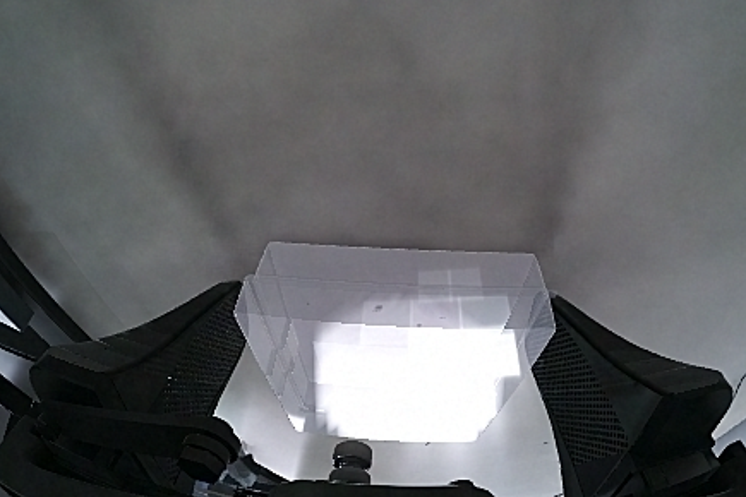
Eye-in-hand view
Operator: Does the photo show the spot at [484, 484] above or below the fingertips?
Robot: below
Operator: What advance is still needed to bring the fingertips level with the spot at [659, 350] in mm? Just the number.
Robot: 29
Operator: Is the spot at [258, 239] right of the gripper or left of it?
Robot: left
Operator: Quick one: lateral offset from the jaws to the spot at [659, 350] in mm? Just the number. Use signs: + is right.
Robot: +151
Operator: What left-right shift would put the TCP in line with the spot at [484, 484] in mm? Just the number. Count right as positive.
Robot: +134
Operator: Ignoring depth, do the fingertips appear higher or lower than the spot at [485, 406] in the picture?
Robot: higher
